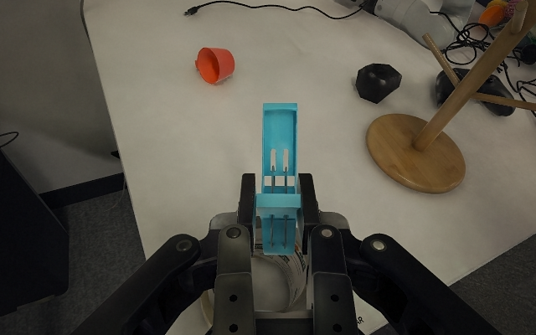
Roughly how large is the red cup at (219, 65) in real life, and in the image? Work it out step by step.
Real span ≈ 7.1 cm
Edge pixels: (195, 65), (234, 65)
Apparent span = 234 - 195 = 39 px
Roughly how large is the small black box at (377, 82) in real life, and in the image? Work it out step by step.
Real span ≈ 6.7 cm
Edge pixels: (365, 66), (388, 95)
Apparent span = sqrt((388 - 365)^2 + (95 - 66)^2) = 37 px
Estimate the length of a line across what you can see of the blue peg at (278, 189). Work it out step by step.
Real span ≈ 10.6 cm
Edge pixels: (278, 103), (278, 254)
Apparent span = 254 - 103 = 151 px
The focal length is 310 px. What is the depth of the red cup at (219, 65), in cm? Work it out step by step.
Distance = focal length * real span / apparent span = 310 * 7.1 / 39 = 56.4 cm
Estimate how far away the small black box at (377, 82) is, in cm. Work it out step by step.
Distance = focal length * real span / apparent span = 310 * 6.7 / 37 = 56.1 cm
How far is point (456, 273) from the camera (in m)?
0.385
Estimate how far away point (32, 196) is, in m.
0.816
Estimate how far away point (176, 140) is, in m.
0.441
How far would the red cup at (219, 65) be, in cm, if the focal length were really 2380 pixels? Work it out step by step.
Distance = focal length * real span / apparent span = 2380 * 7.1 / 39 = 433.3 cm
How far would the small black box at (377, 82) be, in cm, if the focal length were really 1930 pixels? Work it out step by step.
Distance = focal length * real span / apparent span = 1930 * 6.7 / 37 = 349.5 cm
